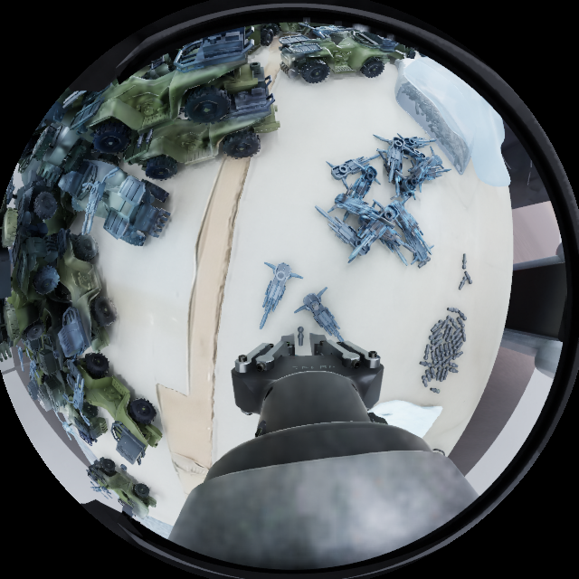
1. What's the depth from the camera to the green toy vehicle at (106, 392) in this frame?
21.0 centimeters
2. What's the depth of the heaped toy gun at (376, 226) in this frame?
19.8 centimeters
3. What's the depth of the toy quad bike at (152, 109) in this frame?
11.6 centimeters
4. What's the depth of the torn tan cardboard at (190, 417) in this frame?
24.6 centimeters
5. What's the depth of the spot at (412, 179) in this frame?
19.6 centimeters
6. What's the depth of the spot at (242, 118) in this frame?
15.8 centimeters
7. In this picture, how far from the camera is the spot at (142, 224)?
18.6 centimeters
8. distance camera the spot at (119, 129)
11.1 centimeters
